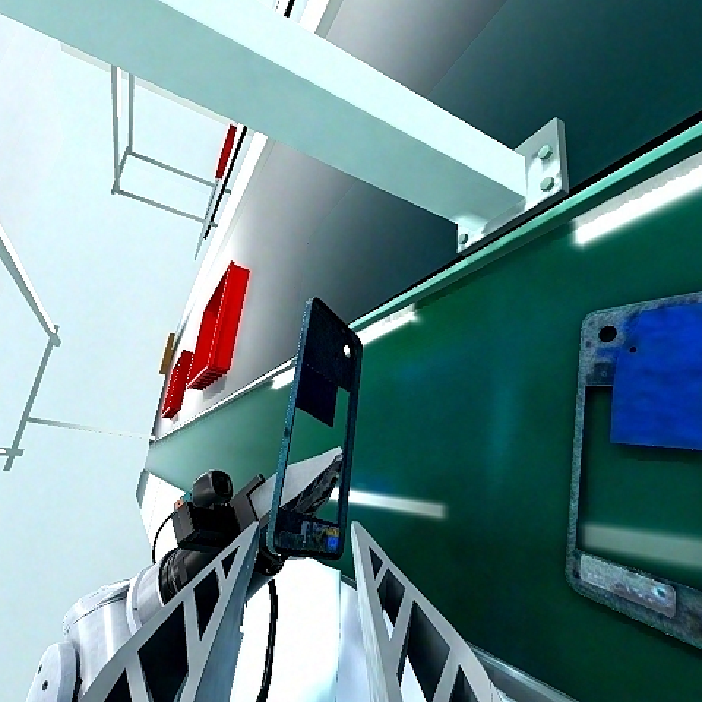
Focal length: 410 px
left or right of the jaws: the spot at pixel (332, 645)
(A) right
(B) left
(A)
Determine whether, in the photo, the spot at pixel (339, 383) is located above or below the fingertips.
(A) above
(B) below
(A)
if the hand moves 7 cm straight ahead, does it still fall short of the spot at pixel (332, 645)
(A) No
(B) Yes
(B)
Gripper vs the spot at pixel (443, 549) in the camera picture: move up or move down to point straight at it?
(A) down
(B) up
(A)
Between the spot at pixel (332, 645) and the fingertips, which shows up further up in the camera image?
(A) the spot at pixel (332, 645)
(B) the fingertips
(B)
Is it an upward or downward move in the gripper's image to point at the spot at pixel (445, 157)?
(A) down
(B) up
(B)
